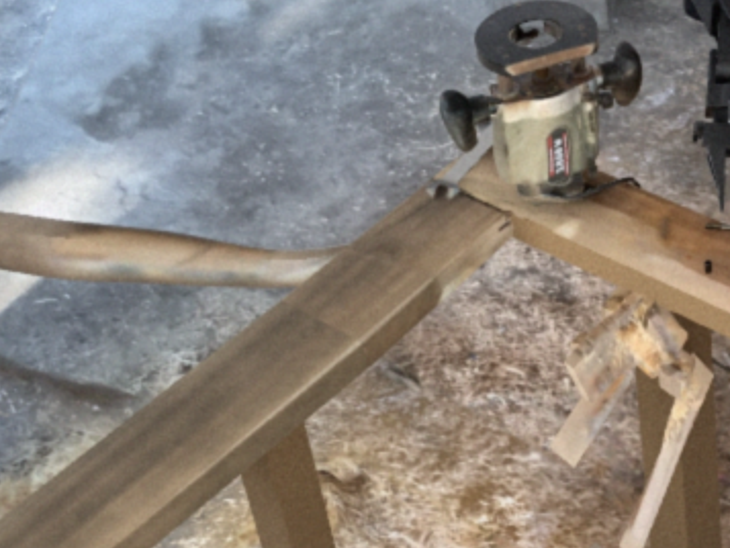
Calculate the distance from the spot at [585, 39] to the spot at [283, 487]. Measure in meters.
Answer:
0.68m
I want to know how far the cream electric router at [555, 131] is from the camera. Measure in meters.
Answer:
2.33m
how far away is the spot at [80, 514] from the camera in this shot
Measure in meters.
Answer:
2.13m
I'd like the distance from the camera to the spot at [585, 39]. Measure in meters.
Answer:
2.26m
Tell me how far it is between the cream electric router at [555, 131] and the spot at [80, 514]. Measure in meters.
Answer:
0.76m
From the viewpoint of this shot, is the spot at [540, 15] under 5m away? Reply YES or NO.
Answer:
YES
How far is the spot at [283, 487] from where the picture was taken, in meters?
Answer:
2.33m
